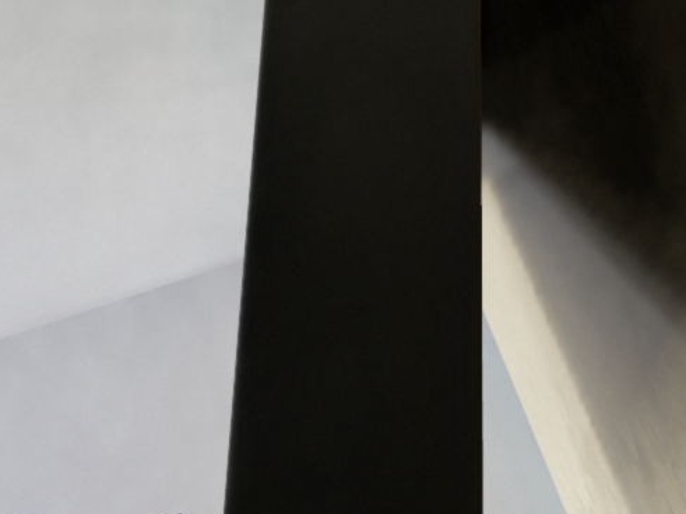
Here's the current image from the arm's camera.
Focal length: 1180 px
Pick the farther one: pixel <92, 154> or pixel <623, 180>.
pixel <92, 154>
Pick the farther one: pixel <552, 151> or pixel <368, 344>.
pixel <552, 151>
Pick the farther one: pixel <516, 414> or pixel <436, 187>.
pixel <516, 414>
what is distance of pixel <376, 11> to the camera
13.1 centimetres
